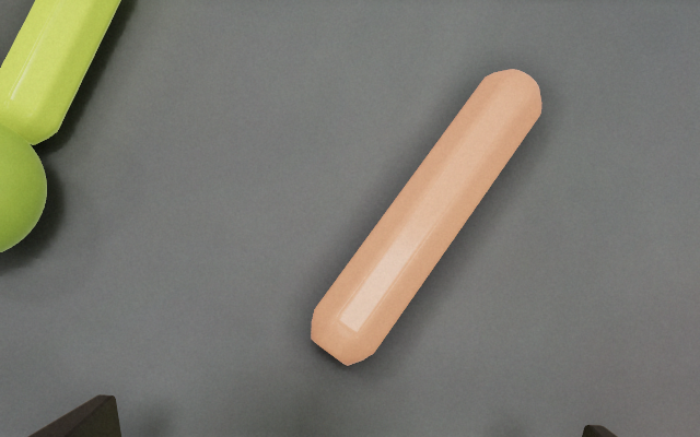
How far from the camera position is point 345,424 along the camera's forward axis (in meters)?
0.151

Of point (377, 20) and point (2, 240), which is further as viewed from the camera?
point (377, 20)

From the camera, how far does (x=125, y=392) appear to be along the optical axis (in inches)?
5.98

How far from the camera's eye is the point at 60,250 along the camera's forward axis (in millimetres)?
160

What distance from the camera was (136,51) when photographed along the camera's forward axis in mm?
173

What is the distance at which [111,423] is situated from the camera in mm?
104

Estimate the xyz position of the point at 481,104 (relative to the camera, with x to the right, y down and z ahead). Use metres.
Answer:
(0.034, -0.029, 0.153)

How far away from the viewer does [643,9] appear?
180 mm

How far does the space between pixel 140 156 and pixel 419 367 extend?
9.5 centimetres

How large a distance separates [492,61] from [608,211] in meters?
0.054

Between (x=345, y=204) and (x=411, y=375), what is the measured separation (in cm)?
4.8

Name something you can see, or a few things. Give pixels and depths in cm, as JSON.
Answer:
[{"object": "pink stick", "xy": [423, 197], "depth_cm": 14.6}]

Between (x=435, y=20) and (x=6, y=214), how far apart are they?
126 millimetres

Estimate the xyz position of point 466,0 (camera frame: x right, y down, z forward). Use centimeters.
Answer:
(3.5, -6.5, 17.9)

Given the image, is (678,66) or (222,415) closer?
(222,415)

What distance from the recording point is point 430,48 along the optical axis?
175mm

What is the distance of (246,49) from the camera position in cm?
17.4

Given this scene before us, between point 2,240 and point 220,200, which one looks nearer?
point 2,240
